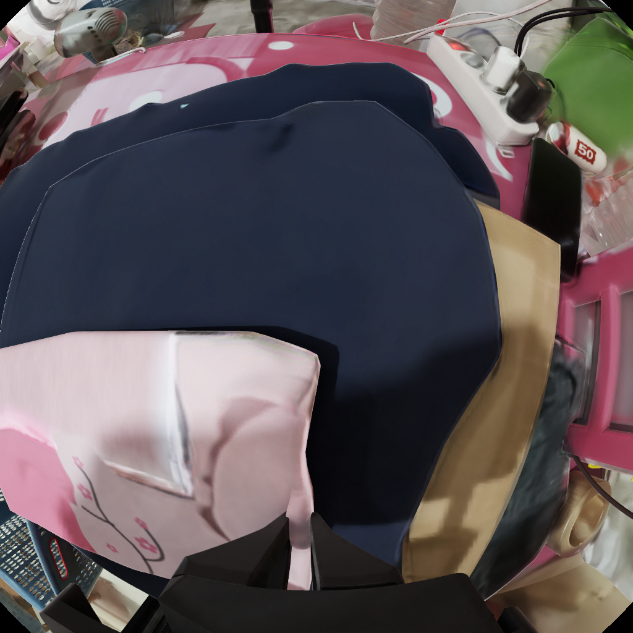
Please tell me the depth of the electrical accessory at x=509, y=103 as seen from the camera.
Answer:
roughly 210 mm
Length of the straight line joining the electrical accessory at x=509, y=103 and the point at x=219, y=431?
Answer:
roughly 390 mm
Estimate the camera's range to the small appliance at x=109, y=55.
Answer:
roughly 347 mm
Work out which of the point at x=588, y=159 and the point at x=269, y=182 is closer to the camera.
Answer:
the point at x=269, y=182
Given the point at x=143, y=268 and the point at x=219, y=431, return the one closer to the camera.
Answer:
the point at x=219, y=431
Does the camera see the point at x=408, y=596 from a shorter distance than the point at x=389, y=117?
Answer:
yep
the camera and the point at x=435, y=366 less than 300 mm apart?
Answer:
yep
